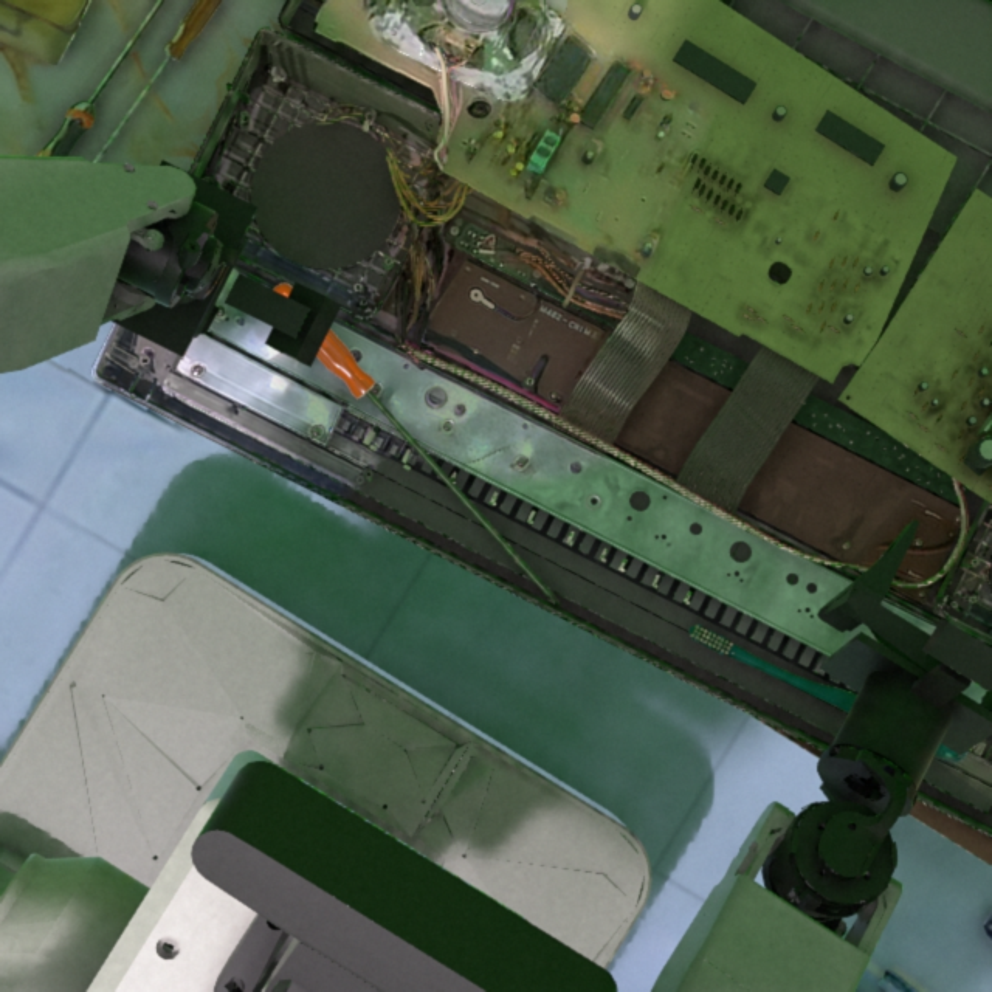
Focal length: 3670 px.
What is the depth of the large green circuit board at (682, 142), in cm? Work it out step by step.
Real span: about 26.4 cm
Opposite edges: (542, 65), (908, 268)
Span in the image = sqrt((908 - 542)^2 + (268 - 65)^2) = 419 px
Distance from the camera = focal length * real span / span in the image = 3670 * 26.4 / 419 = 231.2 cm
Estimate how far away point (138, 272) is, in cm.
209.4
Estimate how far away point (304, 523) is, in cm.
319.8
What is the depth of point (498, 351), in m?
2.352
